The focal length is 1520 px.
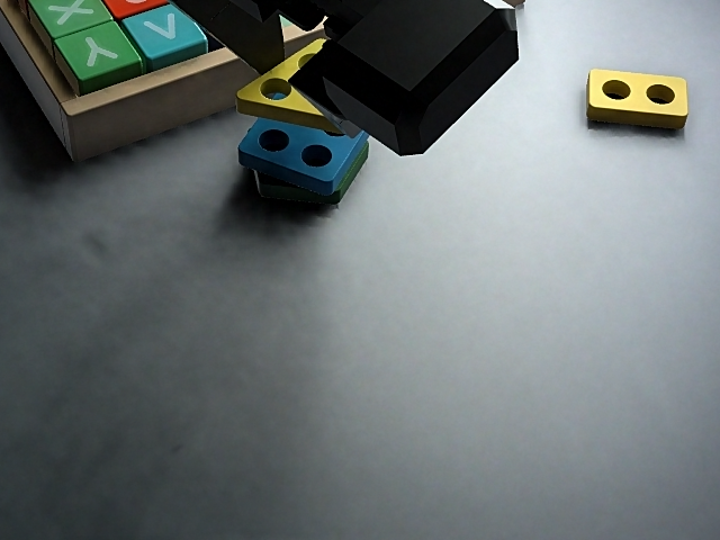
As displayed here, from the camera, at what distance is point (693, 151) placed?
678 millimetres

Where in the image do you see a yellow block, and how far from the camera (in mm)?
(677, 97), 687 mm

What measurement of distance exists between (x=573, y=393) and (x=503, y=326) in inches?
1.60

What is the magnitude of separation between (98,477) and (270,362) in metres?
0.081

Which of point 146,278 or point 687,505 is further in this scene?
point 146,278

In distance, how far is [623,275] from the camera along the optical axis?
24.81 inches

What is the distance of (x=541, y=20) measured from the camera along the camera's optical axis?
0.730 metres

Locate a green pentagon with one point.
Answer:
[278,190]

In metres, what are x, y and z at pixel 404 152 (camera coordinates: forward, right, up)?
(0.517, 0.015, 0.040)

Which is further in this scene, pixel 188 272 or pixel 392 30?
pixel 188 272

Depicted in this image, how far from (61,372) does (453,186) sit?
187mm

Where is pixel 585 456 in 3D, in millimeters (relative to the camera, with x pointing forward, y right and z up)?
(572, 85, -70)

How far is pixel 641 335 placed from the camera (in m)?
0.610

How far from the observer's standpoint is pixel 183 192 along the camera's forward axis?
64.9cm

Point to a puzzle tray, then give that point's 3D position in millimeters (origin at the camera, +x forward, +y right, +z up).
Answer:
[165,88], at (653, -83, 78)

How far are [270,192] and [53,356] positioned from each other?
118mm

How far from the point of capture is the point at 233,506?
552mm

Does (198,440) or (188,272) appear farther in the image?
(188,272)

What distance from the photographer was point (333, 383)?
0.589 m

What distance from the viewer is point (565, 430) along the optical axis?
0.579 meters

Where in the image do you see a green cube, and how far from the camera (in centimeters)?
[108,54], 65.0 centimeters
